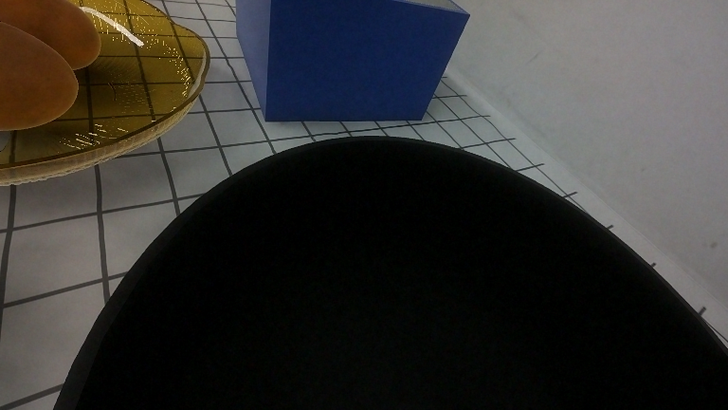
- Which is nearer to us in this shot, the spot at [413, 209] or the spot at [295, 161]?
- the spot at [295, 161]
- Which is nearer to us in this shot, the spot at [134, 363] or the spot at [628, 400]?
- the spot at [134, 363]
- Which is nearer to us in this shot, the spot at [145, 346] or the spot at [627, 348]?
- the spot at [145, 346]
